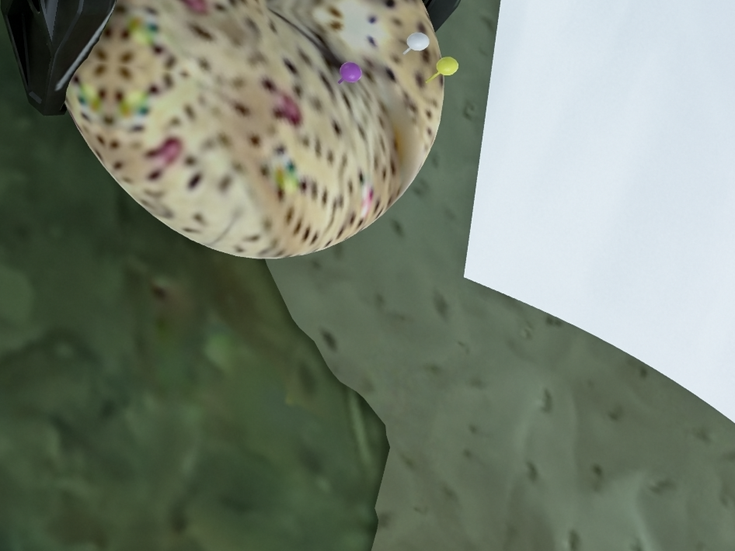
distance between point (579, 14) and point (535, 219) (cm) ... 5
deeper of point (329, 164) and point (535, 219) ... point (535, 219)
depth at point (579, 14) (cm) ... 66
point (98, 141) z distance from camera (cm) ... 53
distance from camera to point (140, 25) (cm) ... 52
